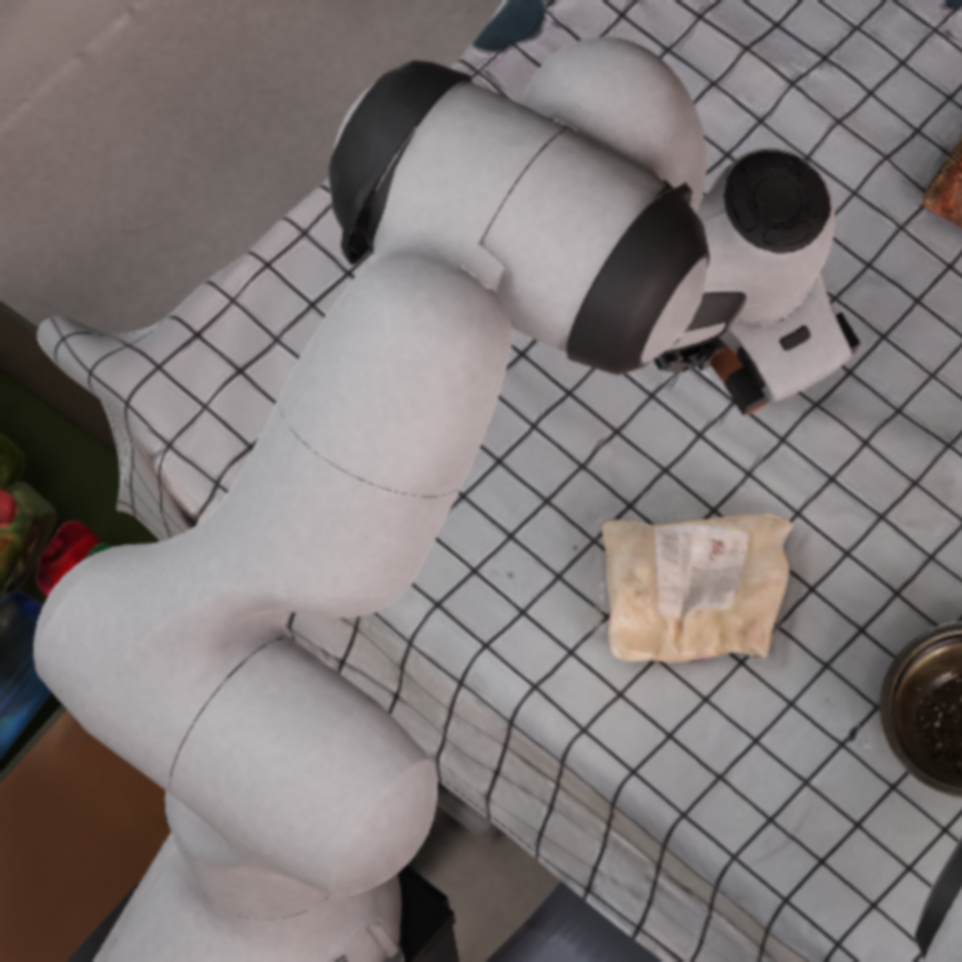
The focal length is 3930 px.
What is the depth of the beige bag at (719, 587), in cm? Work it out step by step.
True span ≈ 12.7 cm
Endpoints: (608, 592), (786, 585)
Span in the image = √((786 - 608)² + (592 - 585)²) = 178 px
Distance = focal length × true span / span in the image = 3930 × 12.7 / 178 = 280.4 cm
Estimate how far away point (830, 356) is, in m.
2.623
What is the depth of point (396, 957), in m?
2.488
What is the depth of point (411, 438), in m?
2.076
